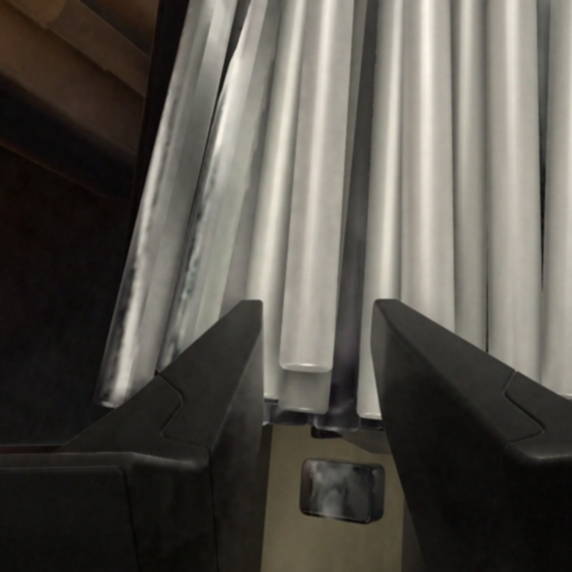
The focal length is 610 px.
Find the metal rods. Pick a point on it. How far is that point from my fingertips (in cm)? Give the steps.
Where the fingertips would meet: at (317, 326), depth ≈ 11.3 cm
Metal rods: at (174, 188), depth ≈ 15.5 cm
Ahead = object depth − fingertip depth = 15.5 − 11.3 = 4.2 cm
Right of the fingertips ≈ -3.4 cm
Down from the fingertips ≈ -3.2 cm
Distance = √(ahead² + right² + down²) = √(4.2² + (-3.4)² + (-3.2)²) = 6.3 cm
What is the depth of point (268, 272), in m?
0.159
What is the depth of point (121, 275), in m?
0.165
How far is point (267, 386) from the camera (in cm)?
15.4
